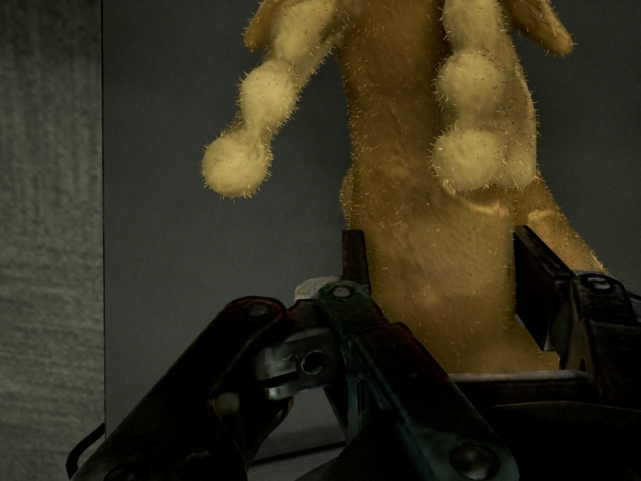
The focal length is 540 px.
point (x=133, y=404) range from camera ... 33 cm
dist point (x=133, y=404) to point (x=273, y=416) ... 24 cm
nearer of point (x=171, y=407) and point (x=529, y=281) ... point (x=171, y=407)
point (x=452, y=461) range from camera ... 7 cm
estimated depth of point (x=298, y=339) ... 12 cm
